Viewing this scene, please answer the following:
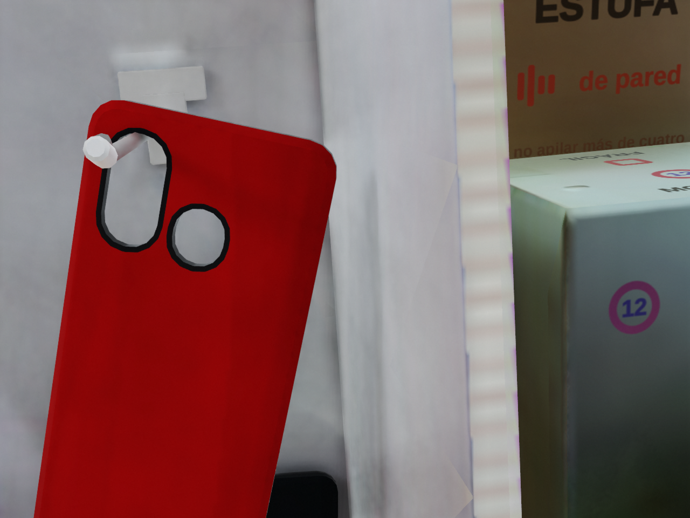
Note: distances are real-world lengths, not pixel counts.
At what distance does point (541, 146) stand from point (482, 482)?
2.727ft

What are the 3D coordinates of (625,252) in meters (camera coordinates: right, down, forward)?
(0.225, -0.005, 0.622)

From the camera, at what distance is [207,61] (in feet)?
1.092

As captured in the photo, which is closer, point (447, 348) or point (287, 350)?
point (447, 348)

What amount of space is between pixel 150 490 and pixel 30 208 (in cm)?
14.5

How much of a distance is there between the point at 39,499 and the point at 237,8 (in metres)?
0.207

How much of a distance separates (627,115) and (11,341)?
0.821 metres

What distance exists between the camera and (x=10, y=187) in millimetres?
331

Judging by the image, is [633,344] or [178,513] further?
[633,344]

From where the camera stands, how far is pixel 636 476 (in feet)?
2.219

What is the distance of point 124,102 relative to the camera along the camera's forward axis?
233 mm

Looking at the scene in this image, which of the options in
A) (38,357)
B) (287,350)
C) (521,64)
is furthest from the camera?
(521,64)

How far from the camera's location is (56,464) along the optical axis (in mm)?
257

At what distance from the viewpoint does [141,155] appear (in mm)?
337

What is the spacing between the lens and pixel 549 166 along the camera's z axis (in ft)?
2.715

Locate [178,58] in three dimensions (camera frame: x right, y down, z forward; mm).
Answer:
(-71, -85, 330)

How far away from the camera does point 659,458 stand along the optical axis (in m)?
0.675
